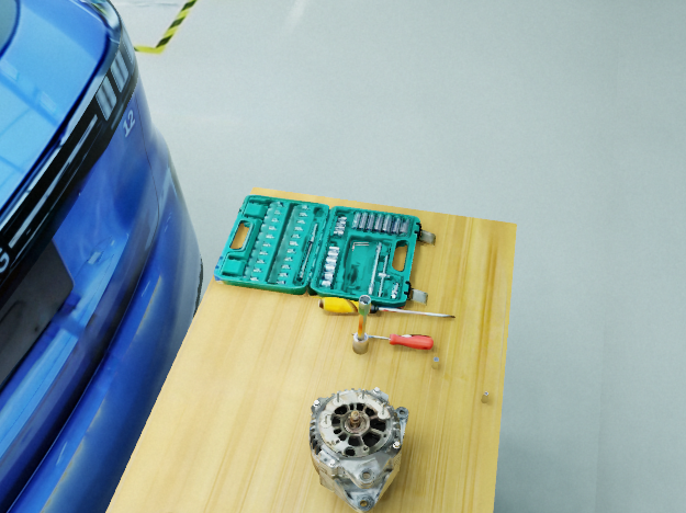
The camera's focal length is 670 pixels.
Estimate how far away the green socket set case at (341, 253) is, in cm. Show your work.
Physical span ≈ 39.1 cm
Opposite edges: (227, 239), (411, 263)
Span in pixels = √((411 − 227)² + (263 − 239)²) = 186 px
Distance = focal length × physical span / span in pixels = 670 × 39.1 / 186 = 140.8 cm
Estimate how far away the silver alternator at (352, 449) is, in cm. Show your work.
Physical span ≈ 17.1 cm
Opposite edges: (344, 500), (363, 389)
Span in pixels = √((363 − 344)² + (500 − 389)²) = 113 px
Distance = focal length × physical span / span in pixels = 670 × 17.1 / 113 = 101.4 cm
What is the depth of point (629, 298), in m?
2.39
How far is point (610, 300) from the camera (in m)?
2.38
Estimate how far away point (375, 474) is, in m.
0.96
